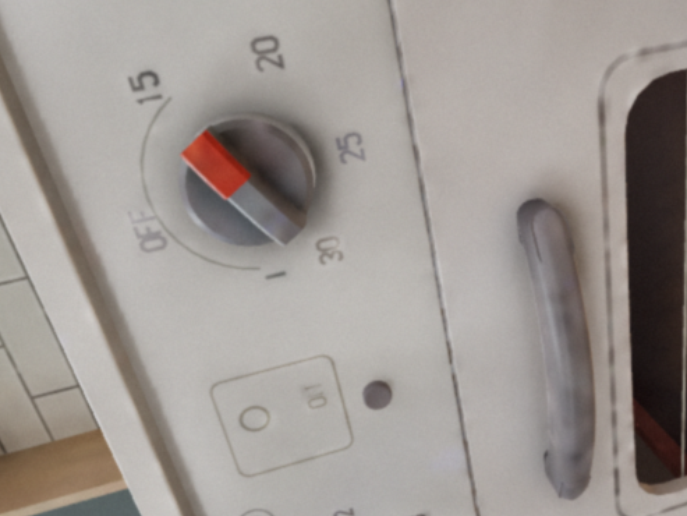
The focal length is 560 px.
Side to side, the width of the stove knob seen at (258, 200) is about 38 millimetres.
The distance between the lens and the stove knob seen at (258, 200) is 154 millimetres.
